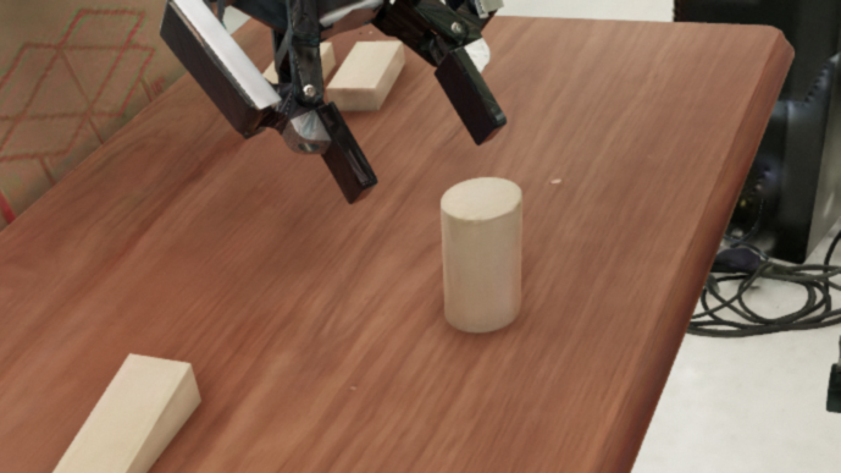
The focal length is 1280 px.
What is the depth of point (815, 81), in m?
1.612
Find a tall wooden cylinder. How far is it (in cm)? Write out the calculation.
Pixel: (474, 278)
Opposite edges: (481, 177), (481, 332)
Apparent size = 332 - 177 = 155 px
True size ≈ 6.3 cm
Distance from the camera = focal length · true size / apparent size = 1280 · 6.3 / 155 = 52.0 cm
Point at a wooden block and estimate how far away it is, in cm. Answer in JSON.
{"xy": [361, 81], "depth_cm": 70.0}
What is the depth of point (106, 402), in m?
0.492
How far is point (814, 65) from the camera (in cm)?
160.2
